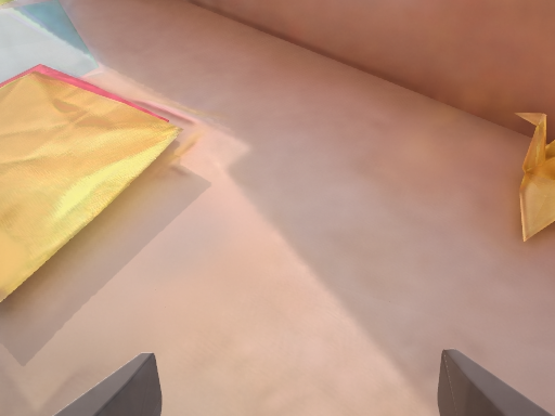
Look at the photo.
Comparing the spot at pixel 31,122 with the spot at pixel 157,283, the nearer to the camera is the spot at pixel 157,283.
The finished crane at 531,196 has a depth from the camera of 12.9 inches.
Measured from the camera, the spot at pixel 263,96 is 16.5 inches away.
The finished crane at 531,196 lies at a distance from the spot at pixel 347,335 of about 6.1 inches.
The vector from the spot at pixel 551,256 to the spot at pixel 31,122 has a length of 13.2 inches.
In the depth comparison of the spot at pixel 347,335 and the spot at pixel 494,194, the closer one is the spot at pixel 347,335.
